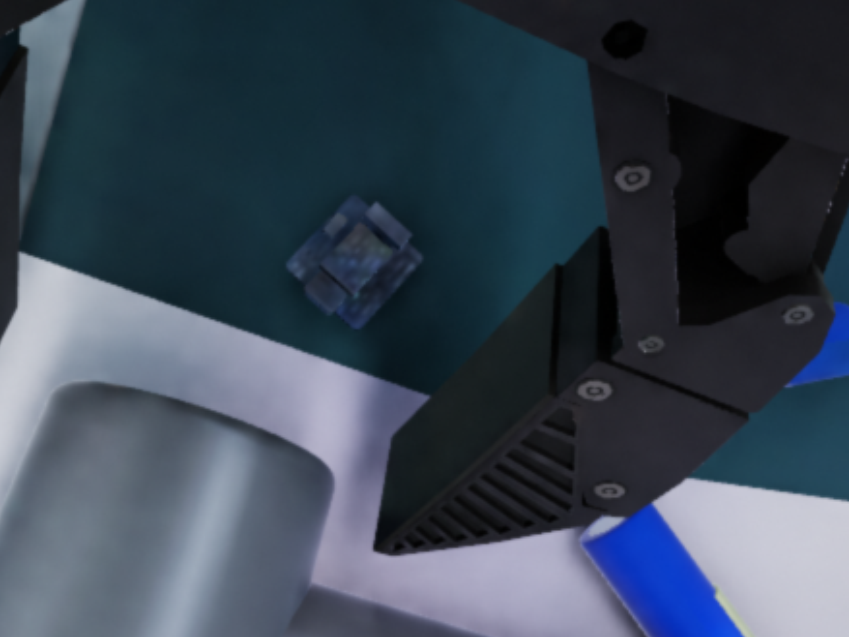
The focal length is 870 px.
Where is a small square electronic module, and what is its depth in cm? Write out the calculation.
Location: (349, 239)
Endpoints: (315, 304), (394, 218)
Apparent size = sqrt((394 - 315)**2 + (304 - 218)**2) = 117 px
True size ~ 3.0 cm
Depth = focal length * true size / apparent size = 870 * 3.0 / 117 = 22.3 cm
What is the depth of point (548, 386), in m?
0.121
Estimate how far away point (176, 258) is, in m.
0.210
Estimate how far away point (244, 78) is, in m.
0.219
